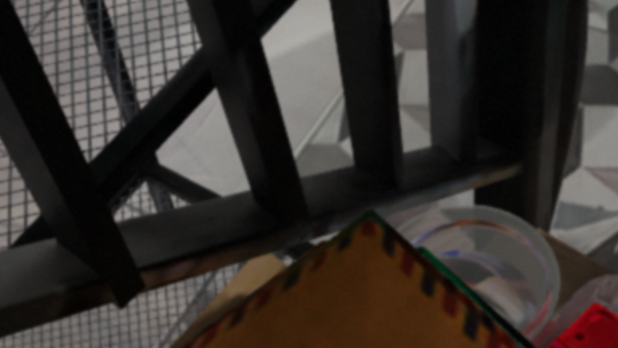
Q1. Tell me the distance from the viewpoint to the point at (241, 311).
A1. approx. 71.3 cm

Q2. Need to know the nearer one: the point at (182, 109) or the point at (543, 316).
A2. the point at (182, 109)

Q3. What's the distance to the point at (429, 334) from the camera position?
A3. approx. 68.2 cm

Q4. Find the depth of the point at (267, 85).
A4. approx. 66.9 cm

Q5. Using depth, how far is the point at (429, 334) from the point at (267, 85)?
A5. approx. 17.1 cm

